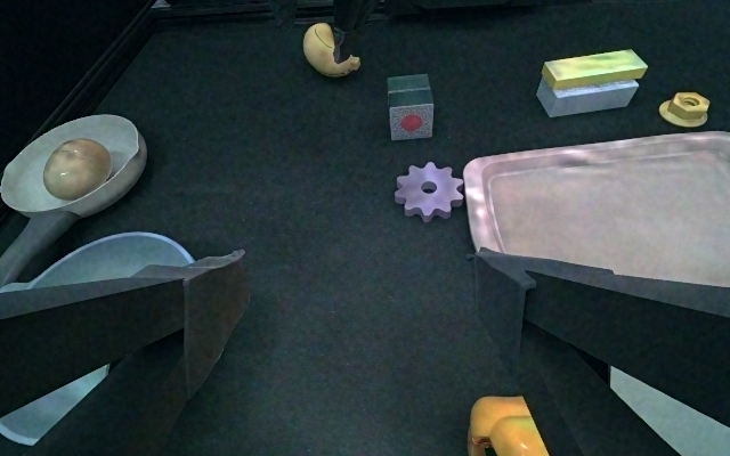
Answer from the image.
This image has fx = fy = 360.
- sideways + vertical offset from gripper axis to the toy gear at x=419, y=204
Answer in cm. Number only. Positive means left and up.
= [-4.4, -4.0]
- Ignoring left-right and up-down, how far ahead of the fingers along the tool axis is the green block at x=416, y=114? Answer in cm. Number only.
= 23.2
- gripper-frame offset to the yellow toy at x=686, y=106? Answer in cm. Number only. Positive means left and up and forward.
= [-26.9, 2.8, 22.6]
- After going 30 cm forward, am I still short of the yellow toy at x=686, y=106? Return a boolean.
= False
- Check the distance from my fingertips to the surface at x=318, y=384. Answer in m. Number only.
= 0.150
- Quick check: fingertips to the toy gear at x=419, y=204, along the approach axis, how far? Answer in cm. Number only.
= 17.4
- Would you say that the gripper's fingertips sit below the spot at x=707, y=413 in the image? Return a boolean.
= False
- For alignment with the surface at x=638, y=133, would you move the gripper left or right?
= right
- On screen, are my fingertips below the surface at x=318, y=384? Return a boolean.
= False
